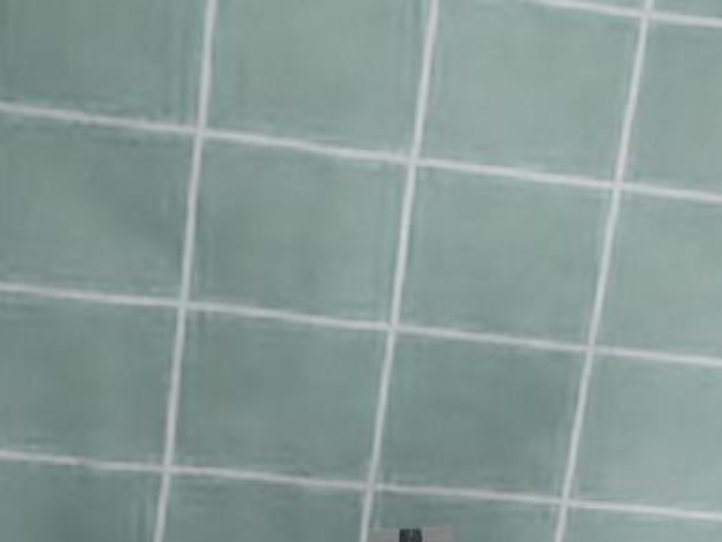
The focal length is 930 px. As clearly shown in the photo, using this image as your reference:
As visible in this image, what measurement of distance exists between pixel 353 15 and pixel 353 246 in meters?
0.050

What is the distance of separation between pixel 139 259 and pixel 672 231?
0.121 metres

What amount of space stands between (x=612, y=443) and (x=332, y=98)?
10.5 centimetres

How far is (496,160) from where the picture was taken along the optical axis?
0.208m

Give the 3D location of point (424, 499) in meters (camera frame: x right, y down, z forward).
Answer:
(0.015, 0.054, 0.221)

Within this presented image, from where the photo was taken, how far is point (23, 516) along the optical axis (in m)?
0.217

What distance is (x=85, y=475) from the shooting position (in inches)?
8.49

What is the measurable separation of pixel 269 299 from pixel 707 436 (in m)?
0.110

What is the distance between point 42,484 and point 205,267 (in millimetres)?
62

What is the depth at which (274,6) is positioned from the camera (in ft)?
0.657

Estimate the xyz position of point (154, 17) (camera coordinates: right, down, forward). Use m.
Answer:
(-0.043, -0.054, 0.200)

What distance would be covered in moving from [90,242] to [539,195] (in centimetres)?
10.0

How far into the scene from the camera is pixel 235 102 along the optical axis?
0.668ft

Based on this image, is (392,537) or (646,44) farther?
(646,44)

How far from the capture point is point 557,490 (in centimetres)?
22.2

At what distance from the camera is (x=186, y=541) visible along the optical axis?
0.220 metres

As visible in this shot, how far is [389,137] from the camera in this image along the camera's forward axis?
20.6 cm

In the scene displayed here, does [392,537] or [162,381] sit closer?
[392,537]

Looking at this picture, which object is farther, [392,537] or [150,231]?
[150,231]

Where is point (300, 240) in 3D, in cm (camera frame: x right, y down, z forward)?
(-1.3, -0.7, 20.9)

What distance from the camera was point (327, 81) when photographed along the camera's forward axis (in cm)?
20.4
